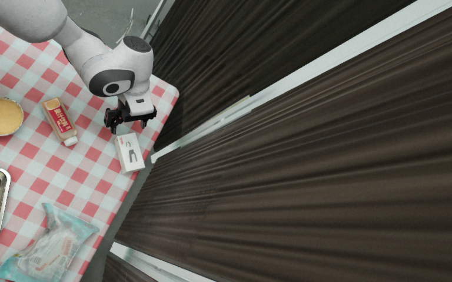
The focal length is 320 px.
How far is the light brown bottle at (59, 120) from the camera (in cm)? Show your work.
True size ≈ 13.7 cm
Edge pixels: (48, 99), (69, 138)
Apparent size = sqrt((69 - 48)^2 + (138 - 99)^2) = 44 px
Distance = focal length * true size / apparent size = 320 * 13.7 / 44 = 99.6 cm
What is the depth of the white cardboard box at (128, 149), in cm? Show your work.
True size ≈ 12.8 cm
Edge pixels: (124, 134), (134, 171)
Apparent size = sqrt((134 - 124)^2 + (171 - 134)^2) = 38 px
Distance = focal length * true size / apparent size = 320 * 12.8 / 38 = 107.8 cm
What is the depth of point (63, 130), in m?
1.009
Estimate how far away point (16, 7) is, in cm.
50.4
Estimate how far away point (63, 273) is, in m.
0.938
